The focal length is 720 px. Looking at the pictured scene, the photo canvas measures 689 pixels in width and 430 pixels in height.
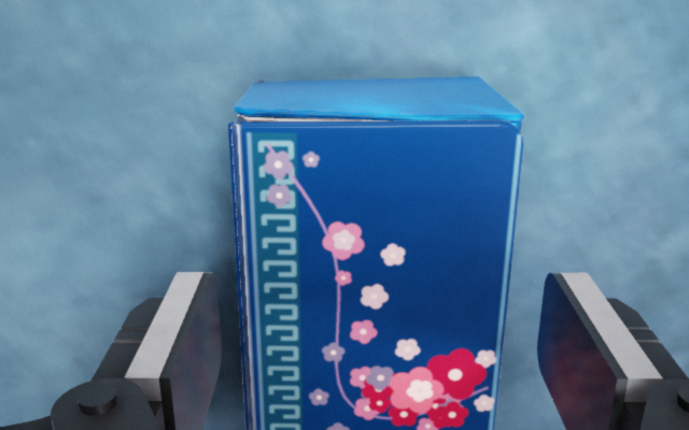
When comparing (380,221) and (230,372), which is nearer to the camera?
(380,221)

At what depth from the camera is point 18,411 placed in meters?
0.199

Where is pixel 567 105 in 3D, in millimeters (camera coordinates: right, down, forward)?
(52, -25, 167)

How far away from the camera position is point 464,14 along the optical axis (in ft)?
0.523

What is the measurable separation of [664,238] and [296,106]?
10.3 centimetres

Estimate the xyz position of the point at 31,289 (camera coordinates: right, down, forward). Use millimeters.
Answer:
(-80, 19, 184)

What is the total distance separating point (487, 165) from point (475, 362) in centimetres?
4.2

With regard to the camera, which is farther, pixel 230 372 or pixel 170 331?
pixel 230 372

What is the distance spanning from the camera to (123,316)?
0.615 ft

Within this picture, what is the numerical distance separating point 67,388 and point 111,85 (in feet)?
0.282

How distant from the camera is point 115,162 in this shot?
17.2 centimetres

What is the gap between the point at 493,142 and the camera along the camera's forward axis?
12.9 centimetres

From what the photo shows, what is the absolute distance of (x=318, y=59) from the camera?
16.3 centimetres

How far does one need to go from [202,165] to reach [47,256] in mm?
47

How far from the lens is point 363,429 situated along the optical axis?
0.502ft

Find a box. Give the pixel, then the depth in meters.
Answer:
(352,241), 0.137 meters

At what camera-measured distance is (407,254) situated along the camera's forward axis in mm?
137

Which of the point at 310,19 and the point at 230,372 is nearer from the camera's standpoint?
the point at 310,19
